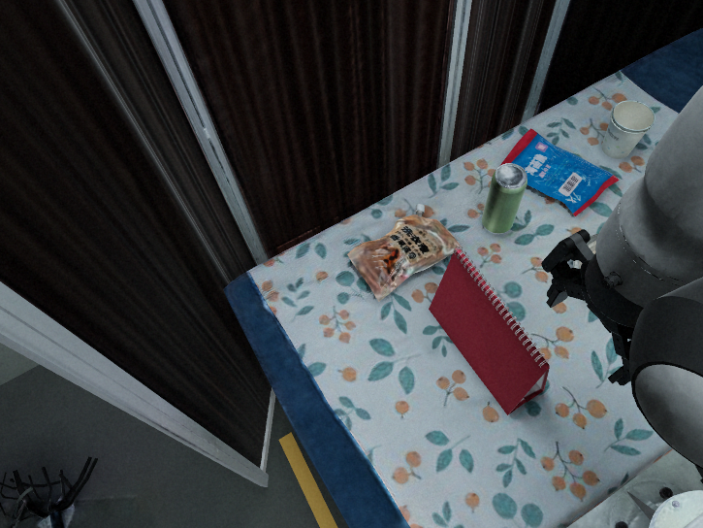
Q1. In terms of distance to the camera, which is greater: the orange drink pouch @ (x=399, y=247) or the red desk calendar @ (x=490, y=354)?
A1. The orange drink pouch

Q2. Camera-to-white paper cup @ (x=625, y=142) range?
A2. 976 millimetres

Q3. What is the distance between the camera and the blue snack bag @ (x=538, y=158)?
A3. 999 millimetres

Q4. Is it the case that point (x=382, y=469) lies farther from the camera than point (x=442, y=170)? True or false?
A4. False

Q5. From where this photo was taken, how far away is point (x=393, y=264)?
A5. 907 millimetres

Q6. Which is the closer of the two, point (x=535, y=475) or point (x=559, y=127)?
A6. Point (x=535, y=475)

